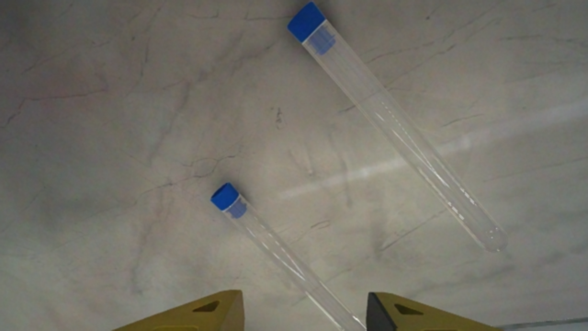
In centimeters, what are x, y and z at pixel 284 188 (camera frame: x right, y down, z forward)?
(-0.6, 1.4, 19.9)

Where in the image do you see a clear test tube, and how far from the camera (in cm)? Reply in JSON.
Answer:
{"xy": [256, 231], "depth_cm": 20.0}

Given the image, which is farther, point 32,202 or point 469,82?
point 32,202

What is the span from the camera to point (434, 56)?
15.1 centimetres

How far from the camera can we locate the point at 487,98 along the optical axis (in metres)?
0.155

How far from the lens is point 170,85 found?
0.182 m

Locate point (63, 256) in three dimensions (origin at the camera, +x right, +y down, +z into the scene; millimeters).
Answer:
(-190, 75, 271)

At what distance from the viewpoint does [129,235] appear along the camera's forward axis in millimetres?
244

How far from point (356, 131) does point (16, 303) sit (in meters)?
0.369

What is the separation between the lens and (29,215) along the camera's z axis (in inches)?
10.04

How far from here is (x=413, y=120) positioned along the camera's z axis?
166 mm

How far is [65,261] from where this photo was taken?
0.273 m

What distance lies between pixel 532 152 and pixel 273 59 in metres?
0.137

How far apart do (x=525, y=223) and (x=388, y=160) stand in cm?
8.4

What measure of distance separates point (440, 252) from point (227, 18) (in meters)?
0.178

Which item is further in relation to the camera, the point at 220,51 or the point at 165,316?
the point at 220,51

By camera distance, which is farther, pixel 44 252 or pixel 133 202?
pixel 44 252

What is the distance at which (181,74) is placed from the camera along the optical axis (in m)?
0.178
